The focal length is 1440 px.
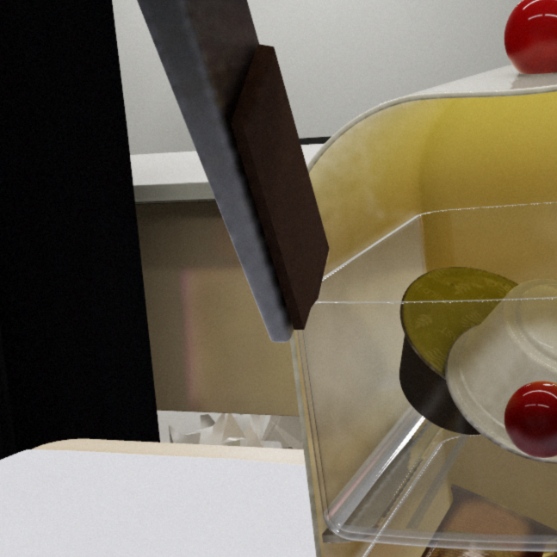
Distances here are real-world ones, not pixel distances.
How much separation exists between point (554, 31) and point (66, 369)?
178.4cm

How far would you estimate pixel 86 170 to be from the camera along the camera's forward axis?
2088mm

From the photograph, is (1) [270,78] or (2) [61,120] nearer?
(1) [270,78]

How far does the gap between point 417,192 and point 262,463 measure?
331 mm

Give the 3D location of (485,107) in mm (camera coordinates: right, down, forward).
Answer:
(71, -59, 493)

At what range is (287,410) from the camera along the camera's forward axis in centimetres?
220.8

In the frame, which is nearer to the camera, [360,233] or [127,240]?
[360,233]

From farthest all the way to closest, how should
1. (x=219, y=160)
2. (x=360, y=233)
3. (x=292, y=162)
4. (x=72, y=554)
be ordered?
(x=72, y=554)
(x=360, y=233)
(x=292, y=162)
(x=219, y=160)

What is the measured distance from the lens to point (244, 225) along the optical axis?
251 millimetres

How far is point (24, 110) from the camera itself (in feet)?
6.81

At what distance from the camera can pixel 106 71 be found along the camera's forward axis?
2.06 m

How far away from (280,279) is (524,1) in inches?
6.74

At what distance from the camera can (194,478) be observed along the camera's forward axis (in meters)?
0.78

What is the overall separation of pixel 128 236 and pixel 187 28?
1.87 meters

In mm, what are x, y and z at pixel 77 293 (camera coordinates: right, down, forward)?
(-293, 23, 2105)

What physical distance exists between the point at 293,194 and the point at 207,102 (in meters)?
0.03

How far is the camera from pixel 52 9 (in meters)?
2.05

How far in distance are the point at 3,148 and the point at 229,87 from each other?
1.87 meters

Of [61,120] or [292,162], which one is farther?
[61,120]

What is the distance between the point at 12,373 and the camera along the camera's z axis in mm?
2107

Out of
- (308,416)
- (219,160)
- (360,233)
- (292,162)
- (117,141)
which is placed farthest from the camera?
(117,141)

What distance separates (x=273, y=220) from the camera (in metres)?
0.25

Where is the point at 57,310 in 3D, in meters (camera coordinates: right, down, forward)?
(-0.323, 0.047, 2.113)
